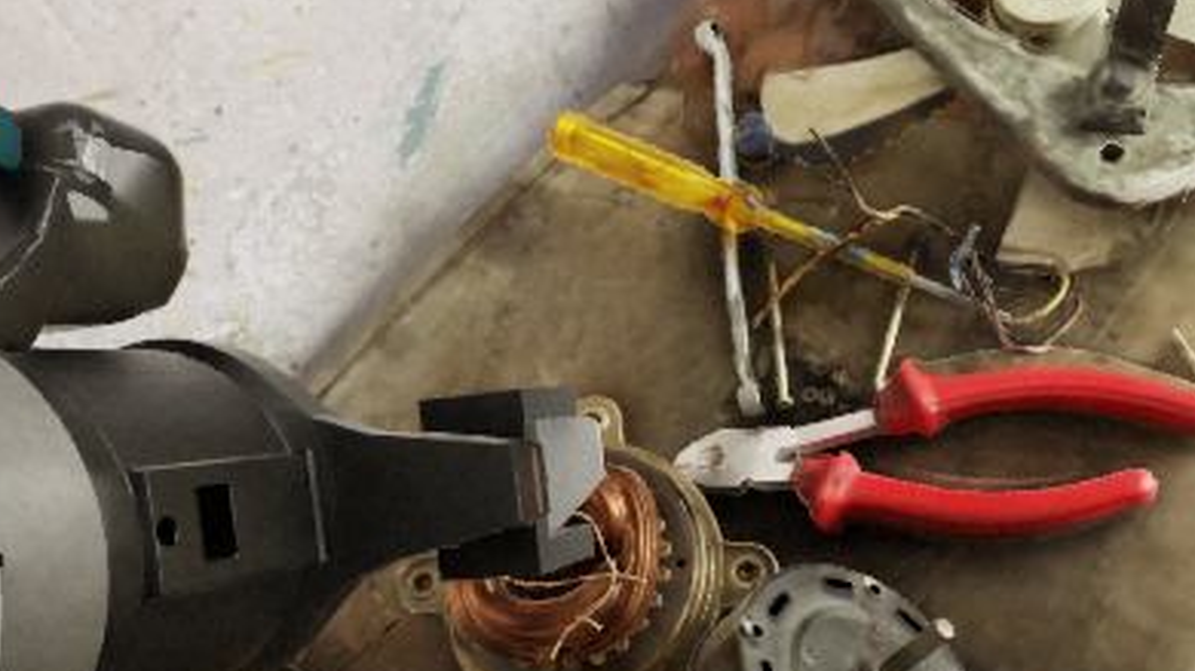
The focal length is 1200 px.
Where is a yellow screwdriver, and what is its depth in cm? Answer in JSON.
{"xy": [746, 203], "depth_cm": 47.2}
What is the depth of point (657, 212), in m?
0.513
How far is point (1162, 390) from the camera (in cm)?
41.0
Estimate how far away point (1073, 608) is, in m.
0.414
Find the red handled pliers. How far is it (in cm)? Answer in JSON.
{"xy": [1110, 393], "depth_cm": 41.5}
